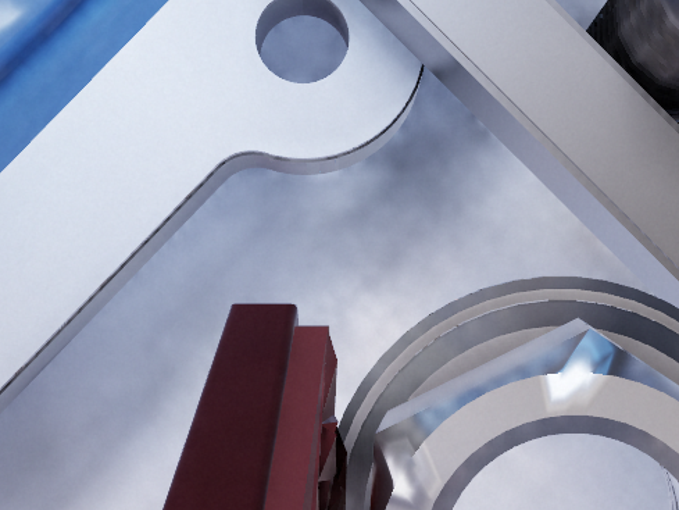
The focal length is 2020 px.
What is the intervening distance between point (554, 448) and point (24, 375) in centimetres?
7.1

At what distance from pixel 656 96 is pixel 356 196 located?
0.198ft

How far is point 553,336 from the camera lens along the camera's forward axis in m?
0.121

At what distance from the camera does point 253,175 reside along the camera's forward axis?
0.251m

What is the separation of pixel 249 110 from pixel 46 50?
0.035 metres

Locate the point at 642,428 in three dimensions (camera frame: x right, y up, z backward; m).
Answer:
(0.017, -0.010, -0.111)

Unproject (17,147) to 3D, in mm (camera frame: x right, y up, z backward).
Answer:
(-35, 12, -225)

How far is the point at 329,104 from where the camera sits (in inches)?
8.20

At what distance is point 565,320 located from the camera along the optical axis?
0.130 metres

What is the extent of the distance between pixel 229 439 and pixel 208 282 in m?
0.142

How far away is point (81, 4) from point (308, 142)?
4.0 cm

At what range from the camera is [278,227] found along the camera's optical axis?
25.1cm

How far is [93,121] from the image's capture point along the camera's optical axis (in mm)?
208

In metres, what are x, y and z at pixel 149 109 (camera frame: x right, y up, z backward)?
(-0.019, 0.015, -0.208)

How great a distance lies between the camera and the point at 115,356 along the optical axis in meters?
0.250

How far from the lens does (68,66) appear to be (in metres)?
0.230

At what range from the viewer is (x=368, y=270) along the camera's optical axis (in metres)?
0.250
